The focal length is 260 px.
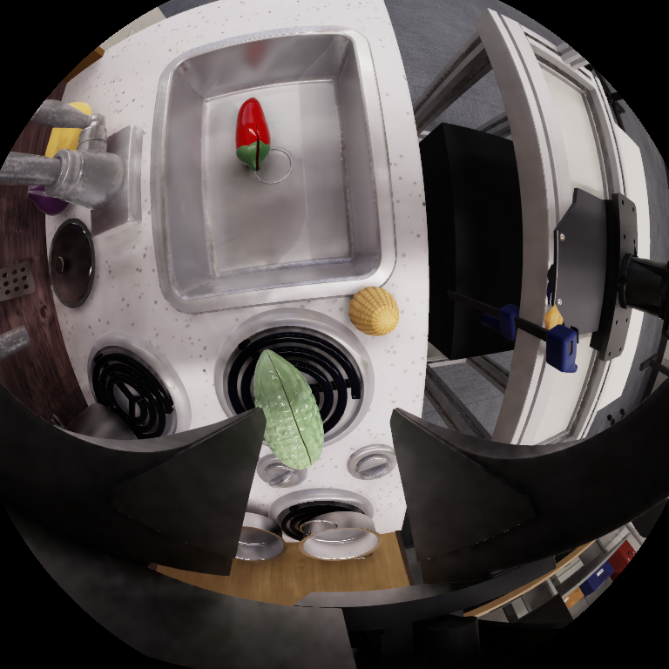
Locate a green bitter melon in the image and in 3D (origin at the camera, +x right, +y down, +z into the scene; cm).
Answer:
[289, 415], at (-2.7, 4.8, 14.8)

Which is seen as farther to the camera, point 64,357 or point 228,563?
point 64,357

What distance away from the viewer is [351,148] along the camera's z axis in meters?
0.18

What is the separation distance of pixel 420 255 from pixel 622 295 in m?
0.26

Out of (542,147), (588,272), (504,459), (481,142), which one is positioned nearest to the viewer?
(504,459)

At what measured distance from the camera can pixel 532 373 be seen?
0.675 ft

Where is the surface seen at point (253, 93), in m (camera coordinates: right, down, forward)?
(-0.083, -0.246, 0.171)

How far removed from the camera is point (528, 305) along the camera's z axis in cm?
20.6

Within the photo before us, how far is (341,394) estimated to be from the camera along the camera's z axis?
18.7 cm

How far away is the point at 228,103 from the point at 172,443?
29.9 centimetres

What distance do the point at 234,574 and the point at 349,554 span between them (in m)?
0.17

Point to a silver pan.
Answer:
[329,544]

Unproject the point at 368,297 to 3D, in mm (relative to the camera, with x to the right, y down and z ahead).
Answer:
(22, -24, 162)

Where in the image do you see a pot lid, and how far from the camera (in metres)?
[74,243], 0.136 metres

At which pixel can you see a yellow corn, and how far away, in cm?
(381, 309), 15.2 cm

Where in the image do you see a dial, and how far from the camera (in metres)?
[382, 462], 0.226 metres

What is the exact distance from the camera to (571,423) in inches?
11.24

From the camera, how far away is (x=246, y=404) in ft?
0.60

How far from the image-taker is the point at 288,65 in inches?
5.68

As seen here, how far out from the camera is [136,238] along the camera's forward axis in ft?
0.50

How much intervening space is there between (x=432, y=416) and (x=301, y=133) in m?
1.00

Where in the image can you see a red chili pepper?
(253, 135)

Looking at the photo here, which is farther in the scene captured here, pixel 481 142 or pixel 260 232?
pixel 481 142
